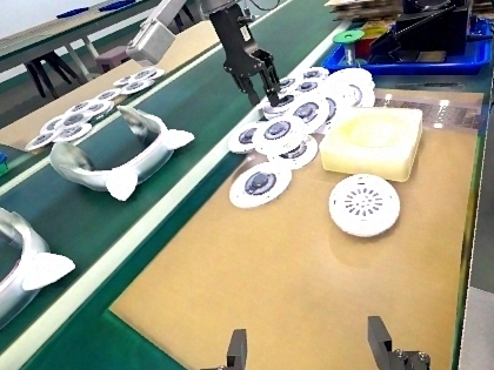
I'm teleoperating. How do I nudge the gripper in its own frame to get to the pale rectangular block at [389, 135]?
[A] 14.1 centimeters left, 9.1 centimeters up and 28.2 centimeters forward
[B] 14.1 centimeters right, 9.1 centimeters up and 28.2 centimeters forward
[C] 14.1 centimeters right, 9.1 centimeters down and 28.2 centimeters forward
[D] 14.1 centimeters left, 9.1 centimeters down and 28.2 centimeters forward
B
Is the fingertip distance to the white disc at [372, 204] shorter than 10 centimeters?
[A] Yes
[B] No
B
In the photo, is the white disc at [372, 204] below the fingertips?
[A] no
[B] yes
A
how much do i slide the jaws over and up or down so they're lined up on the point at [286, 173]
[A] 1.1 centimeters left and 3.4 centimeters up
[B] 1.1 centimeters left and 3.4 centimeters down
A
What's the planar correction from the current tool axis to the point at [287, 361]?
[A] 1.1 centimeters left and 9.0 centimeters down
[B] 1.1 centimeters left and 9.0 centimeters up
A
